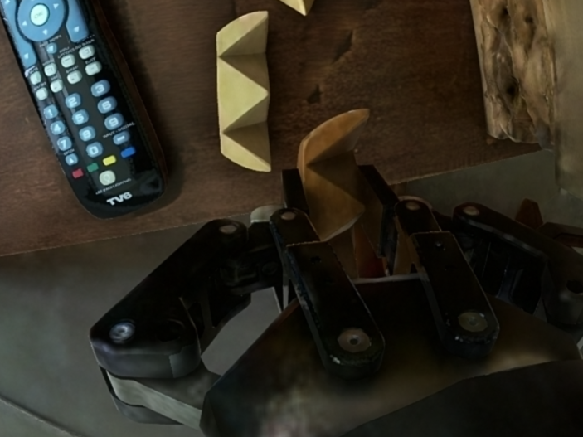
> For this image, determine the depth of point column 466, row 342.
approx. 7.5 centimeters
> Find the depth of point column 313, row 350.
approx. 8.2 centimeters
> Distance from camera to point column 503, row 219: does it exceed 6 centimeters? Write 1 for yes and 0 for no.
1
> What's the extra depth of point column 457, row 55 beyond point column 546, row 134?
approx. 4.5 centimeters
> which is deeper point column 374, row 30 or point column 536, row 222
point column 536, row 222
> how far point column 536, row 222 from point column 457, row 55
approx. 82.4 centimeters
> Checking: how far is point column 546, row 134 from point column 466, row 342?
approx. 13.4 centimeters
